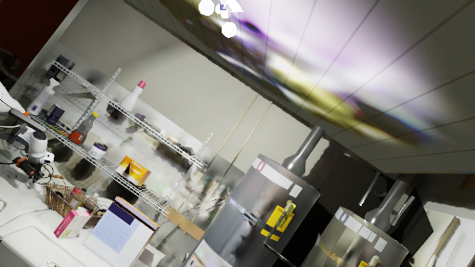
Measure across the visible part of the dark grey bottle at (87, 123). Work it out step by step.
True size ≈ 24.6 cm
Opposite edges: (73, 143), (95, 113)
Size in the image = √((95 − 73)² + (143 − 113)²) = 37 px
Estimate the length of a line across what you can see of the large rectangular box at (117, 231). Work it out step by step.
True size ≈ 28.9 cm
Opposite edges: (100, 219), (143, 251)
Size in the image = √((143 − 100)² + (251 − 219)²) = 54 px
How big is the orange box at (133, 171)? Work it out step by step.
True size ≈ 20.1 cm
Opposite edges: (120, 162), (145, 180)
Size in the image = √((145 − 120)² + (180 − 162)²) = 31 px
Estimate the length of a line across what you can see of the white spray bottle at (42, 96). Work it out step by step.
True size ≈ 27.0 cm
Opposite edges: (30, 113), (56, 80)
Size in the image = √((56 − 30)² + (113 − 80)²) = 42 px
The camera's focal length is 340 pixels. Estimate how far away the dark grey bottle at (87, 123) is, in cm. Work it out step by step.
Distance = focal length × true size / size in the image = 340 × 24.6 / 37 = 226.1 cm
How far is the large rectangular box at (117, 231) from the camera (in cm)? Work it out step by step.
Distance = focal length × true size / size in the image = 340 × 28.9 / 54 = 182.0 cm
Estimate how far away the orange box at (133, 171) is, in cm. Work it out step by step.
Distance = focal length × true size / size in the image = 340 × 20.1 / 31 = 220.5 cm
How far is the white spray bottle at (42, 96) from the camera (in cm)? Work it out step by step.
Distance = focal length × true size / size in the image = 340 × 27.0 / 42 = 218.6 cm
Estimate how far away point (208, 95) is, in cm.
259.6
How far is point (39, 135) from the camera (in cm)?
186.2
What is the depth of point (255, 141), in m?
2.566
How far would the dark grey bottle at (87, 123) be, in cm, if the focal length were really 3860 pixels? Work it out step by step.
Distance = focal length × true size / size in the image = 3860 × 24.6 / 37 = 2566.4 cm
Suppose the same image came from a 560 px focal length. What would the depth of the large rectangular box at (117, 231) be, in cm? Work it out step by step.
Distance = focal length × true size / size in the image = 560 × 28.9 / 54 = 299.7 cm
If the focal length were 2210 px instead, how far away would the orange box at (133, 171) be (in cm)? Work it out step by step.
Distance = focal length × true size / size in the image = 2210 × 20.1 / 31 = 1432.9 cm
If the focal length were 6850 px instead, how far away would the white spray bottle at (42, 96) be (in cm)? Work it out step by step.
Distance = focal length × true size / size in the image = 6850 × 27.0 / 42 = 4403.6 cm
